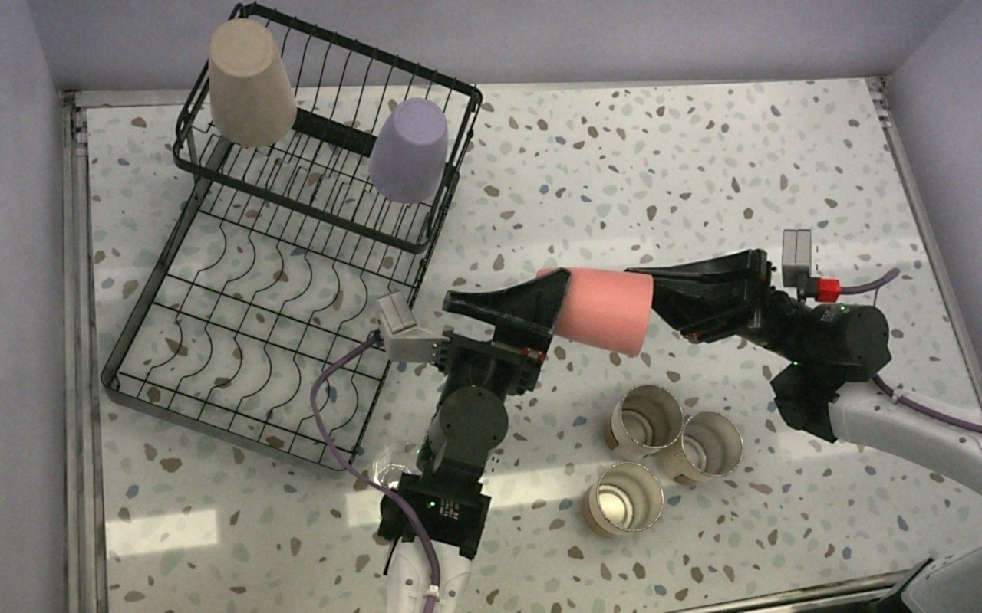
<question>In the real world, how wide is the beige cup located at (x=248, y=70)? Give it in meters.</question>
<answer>About 0.080 m.</answer>
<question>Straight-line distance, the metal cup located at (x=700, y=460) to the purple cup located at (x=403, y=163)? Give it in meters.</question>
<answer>About 0.533 m.</answer>
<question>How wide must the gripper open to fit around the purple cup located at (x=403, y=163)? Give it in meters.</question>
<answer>About 0.072 m.</answer>
